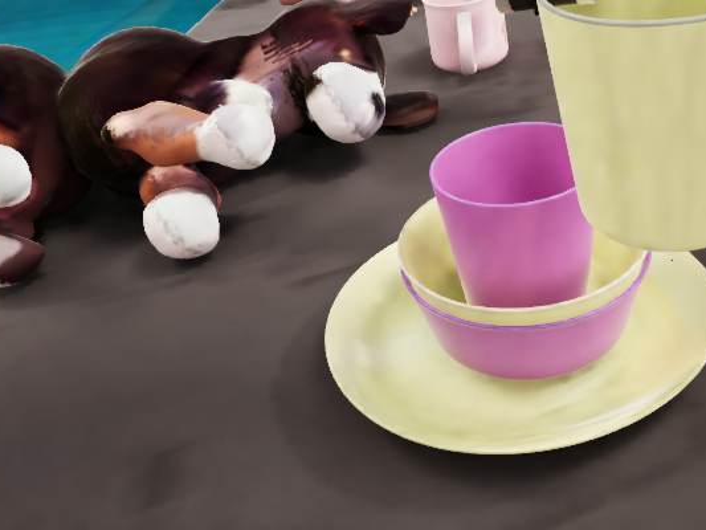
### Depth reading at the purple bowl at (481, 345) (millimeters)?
~359 millimeters

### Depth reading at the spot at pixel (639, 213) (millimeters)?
~244 millimeters

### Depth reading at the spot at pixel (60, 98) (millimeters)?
~567 millimeters

